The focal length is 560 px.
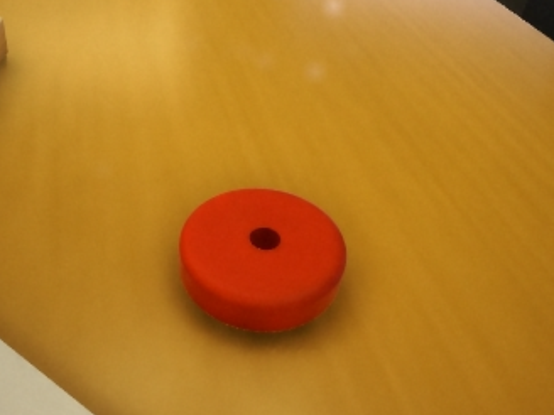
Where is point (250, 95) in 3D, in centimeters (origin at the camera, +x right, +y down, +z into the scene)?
(-0.9, -3.8, 18.9)

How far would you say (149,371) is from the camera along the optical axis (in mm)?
107

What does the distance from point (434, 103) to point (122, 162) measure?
4.43 inches

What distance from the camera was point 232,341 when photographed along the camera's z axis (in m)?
0.11

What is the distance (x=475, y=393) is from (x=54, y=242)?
97 mm

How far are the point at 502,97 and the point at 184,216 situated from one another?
0.450ft

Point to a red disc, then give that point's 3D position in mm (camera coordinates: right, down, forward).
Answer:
[222, 248], at (-12, 9, 119)

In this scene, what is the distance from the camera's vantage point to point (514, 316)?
0.420 feet

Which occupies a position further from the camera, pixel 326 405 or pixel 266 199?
pixel 266 199

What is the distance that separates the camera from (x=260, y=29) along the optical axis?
230 mm

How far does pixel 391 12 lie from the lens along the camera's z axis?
26.2 centimetres

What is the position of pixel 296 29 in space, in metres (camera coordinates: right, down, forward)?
(0.008, -0.075, 0.234)

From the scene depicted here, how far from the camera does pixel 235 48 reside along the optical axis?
21.4 centimetres

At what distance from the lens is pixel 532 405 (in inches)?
4.37

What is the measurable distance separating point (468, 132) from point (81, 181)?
12.4cm

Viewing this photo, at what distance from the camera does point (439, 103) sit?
0.20 m

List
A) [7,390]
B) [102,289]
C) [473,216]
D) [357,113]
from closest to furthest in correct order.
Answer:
[7,390] < [102,289] < [473,216] < [357,113]

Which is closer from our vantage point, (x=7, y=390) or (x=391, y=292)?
(x=7, y=390)
